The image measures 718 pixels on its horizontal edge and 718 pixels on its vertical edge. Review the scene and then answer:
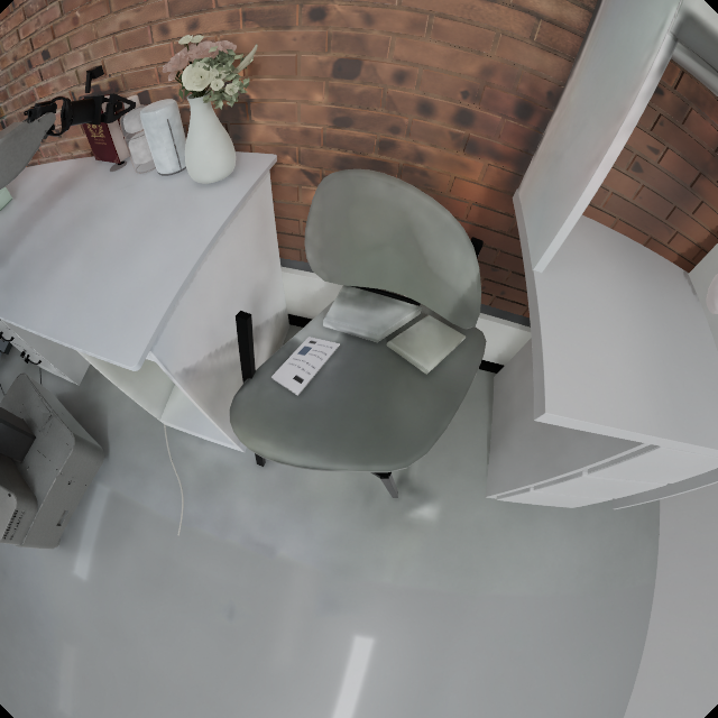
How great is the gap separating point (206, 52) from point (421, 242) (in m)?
0.589

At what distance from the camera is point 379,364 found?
31.81 inches

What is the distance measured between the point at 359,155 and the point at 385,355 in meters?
0.484

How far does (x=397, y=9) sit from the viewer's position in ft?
1.274

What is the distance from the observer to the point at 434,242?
692mm

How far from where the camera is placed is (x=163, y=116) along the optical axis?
20.53 inches

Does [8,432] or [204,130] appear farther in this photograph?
[8,432]

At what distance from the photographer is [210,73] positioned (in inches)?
16.45

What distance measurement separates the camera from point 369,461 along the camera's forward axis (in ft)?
2.298

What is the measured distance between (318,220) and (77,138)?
92.1cm

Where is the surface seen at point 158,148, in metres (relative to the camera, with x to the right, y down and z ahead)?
(-0.456, -0.479, 0.585)

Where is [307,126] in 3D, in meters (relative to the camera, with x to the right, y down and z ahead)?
(-0.117, -0.533, 0.656)

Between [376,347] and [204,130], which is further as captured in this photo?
[376,347]

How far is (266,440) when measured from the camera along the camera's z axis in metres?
0.699

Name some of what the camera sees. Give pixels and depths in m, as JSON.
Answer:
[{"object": "grey padded chair", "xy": [330, 421], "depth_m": 0.733}, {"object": "white printed card", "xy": [301, 369], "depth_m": 0.775}, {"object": "flower bouquet", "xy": [199, 76], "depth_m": 0.419}, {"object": "white vase", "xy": [205, 160], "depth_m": 0.580}]

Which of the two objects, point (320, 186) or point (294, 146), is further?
point (294, 146)

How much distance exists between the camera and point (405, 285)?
786 mm

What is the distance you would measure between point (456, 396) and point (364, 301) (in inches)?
12.64
